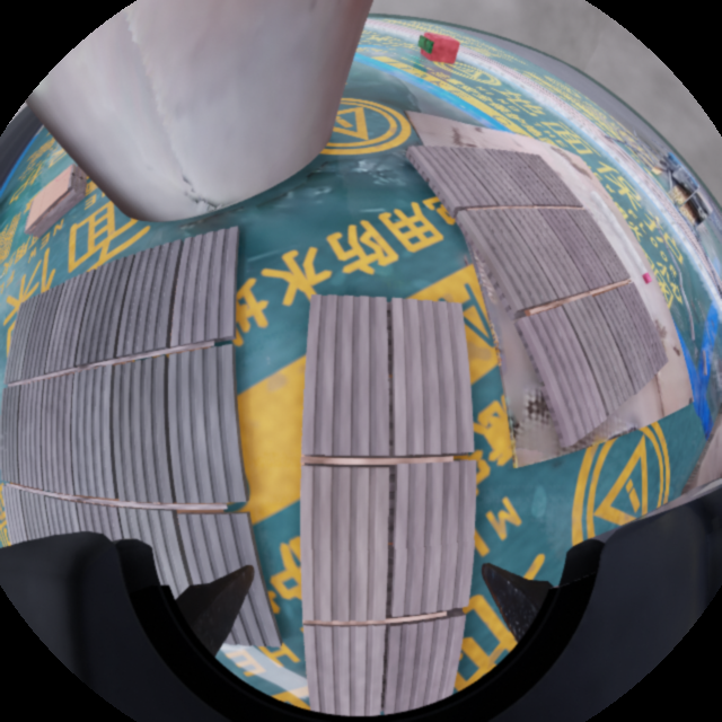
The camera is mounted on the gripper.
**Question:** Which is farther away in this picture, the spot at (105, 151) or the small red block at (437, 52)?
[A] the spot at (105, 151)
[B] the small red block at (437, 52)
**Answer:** B

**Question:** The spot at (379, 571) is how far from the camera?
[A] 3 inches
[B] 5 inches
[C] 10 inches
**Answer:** B

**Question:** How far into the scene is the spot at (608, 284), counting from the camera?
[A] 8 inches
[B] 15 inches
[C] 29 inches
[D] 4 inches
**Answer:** A

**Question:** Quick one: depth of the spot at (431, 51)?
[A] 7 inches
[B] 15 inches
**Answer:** B

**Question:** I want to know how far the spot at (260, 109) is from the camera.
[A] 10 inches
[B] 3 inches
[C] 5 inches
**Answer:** C

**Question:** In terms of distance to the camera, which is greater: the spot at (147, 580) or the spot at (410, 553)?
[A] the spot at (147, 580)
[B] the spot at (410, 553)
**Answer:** B

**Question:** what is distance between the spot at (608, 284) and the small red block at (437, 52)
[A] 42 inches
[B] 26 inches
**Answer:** B

